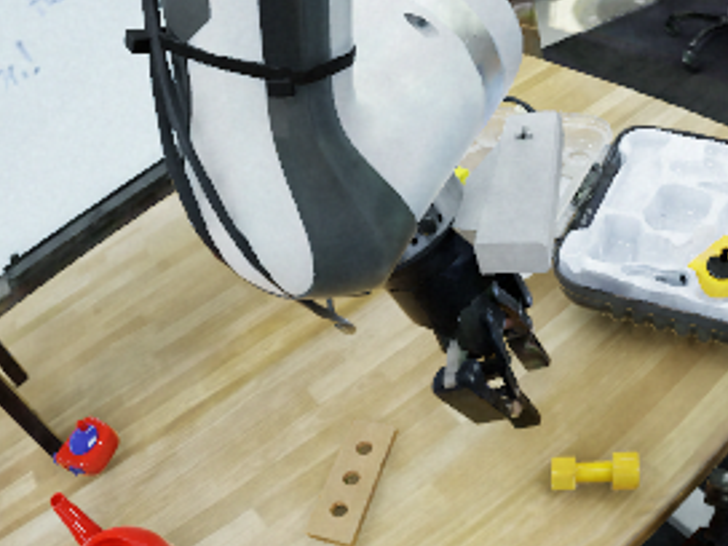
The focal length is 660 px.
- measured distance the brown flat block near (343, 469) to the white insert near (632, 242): 0.350 m
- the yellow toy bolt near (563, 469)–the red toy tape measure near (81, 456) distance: 0.440 m
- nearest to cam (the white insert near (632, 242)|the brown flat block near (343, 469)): The brown flat block
